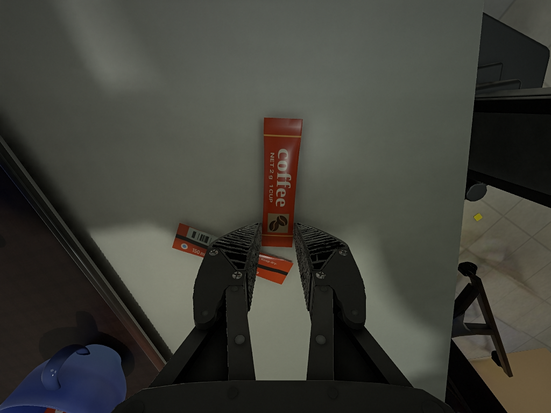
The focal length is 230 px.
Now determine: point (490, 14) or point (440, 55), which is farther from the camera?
point (490, 14)

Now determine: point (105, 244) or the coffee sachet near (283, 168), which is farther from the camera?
point (105, 244)

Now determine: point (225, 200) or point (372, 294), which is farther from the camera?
point (372, 294)

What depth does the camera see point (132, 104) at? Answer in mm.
149 mm

